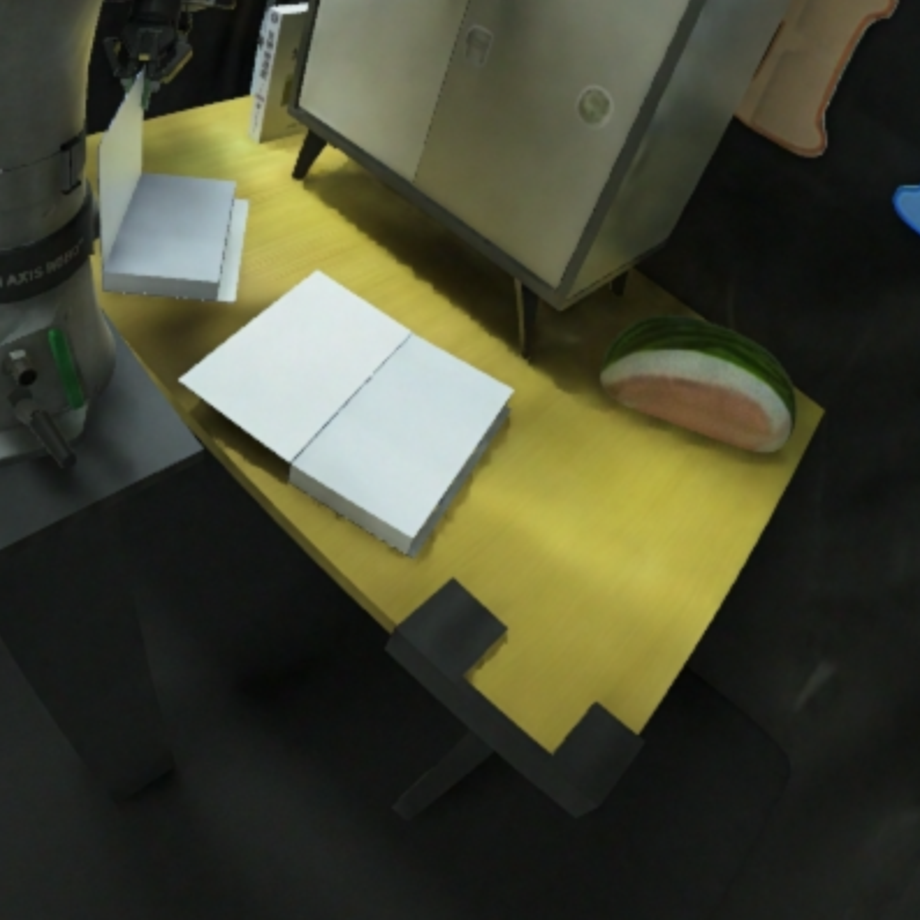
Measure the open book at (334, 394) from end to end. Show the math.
Physical size ~ 30.8 cm
Endpoints: (236, 333), (466, 477)
Apparent size = sqrt((466 - 236)**2 + (477 - 333)**2) = 271 px
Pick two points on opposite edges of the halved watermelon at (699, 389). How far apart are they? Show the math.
Physical size ~ 14.8 cm
Endpoints: (686, 427), (723, 326)
Apparent size = sqrt((723 - 686)**2 + (427 - 326)**2) = 108 px
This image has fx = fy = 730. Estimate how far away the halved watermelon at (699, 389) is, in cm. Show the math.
Depth = focal length * physical size / apparent size = 730 * 14.8 / 108 = 100.0 cm
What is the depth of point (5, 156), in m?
0.304
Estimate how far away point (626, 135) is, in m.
0.747
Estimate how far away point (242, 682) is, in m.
1.237
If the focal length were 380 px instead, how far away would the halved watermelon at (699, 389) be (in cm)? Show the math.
Depth = focal length * physical size / apparent size = 380 * 14.8 / 108 = 52.1 cm
